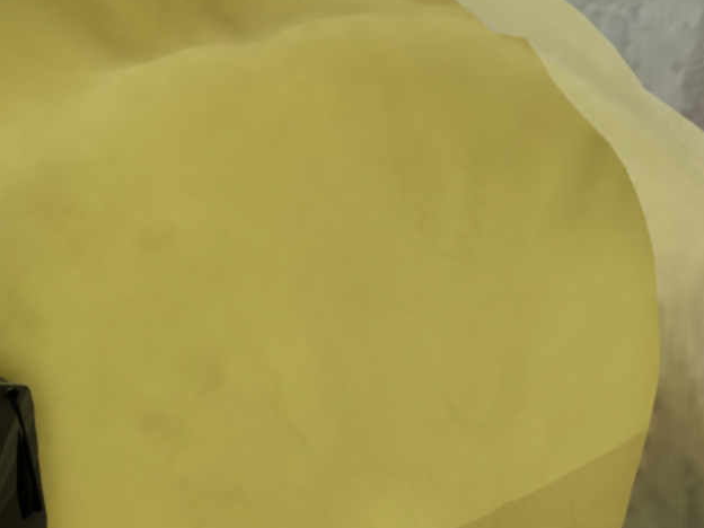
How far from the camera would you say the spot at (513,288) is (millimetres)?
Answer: 92 millimetres
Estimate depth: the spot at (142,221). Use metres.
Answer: 0.081 metres
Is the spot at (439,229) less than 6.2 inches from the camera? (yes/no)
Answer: yes
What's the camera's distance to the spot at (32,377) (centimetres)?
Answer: 8.0 centimetres
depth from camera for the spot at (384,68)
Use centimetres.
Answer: 7.3 centimetres
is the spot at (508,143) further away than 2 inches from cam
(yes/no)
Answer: yes
